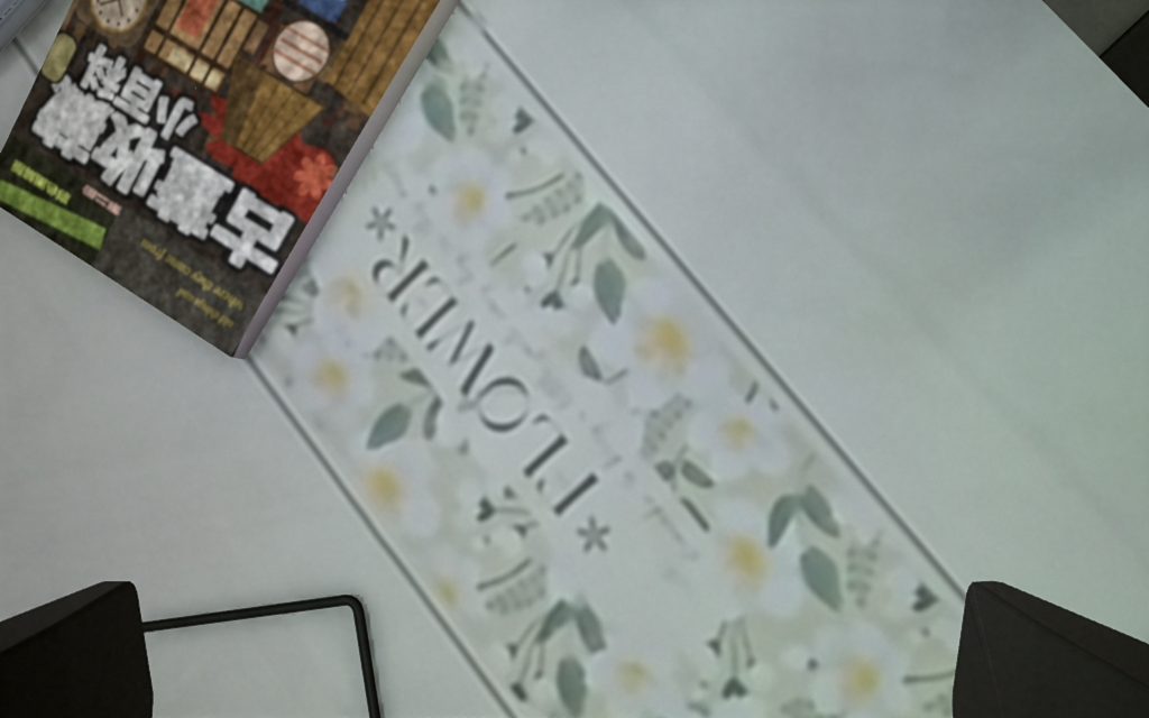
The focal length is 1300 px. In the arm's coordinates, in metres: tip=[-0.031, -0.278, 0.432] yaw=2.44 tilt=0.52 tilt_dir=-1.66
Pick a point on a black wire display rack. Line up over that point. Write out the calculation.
Black wire display rack: at (270, 608)
Where the gripper would land: (884, 440)
Error right in the image ≈ -0.239 m
Error up in the image ≈ -0.070 m
Image right, in the arm's axes = (cos(yaw), sin(yaw)) = (cos(2.44), sin(2.44)) = (-0.764, 0.645)
Image up, in the arm's axes = (-sin(yaw), cos(yaw)) = (-0.645, -0.764)
Move = error right × image right + error up × image up = -0.239 × (-0.764, 0.645) + (-0.070) × (-0.645, -0.764) = (0.228, -0.101) m
Goal = tip + move = (-0.031, -0.278) + (0.228, -0.101) = (0.197, -0.379) m
Distance to move = √(0.228² + (-0.101)²) = 0.249 m
Lined up already (within 0.02 m)? 0.249 ≥ 0.02, so no
